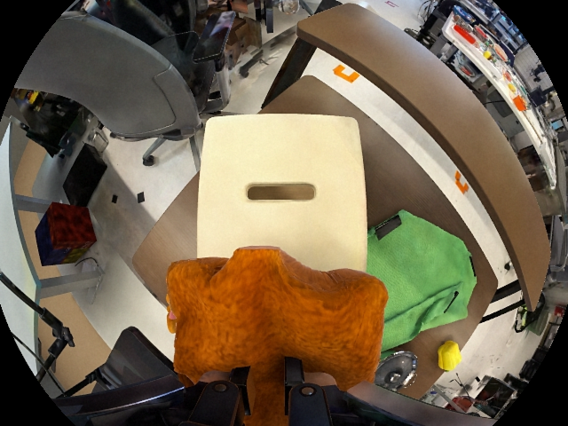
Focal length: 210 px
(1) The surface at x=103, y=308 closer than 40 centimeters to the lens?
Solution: no
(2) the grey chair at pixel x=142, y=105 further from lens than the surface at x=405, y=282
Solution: yes
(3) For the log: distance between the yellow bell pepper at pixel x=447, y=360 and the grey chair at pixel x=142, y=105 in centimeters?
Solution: My estimate is 93 centimeters.
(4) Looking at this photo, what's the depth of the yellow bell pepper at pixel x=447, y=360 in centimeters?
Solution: 22 centimeters, roughly.
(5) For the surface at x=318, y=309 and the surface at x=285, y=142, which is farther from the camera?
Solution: It would be the surface at x=285, y=142.
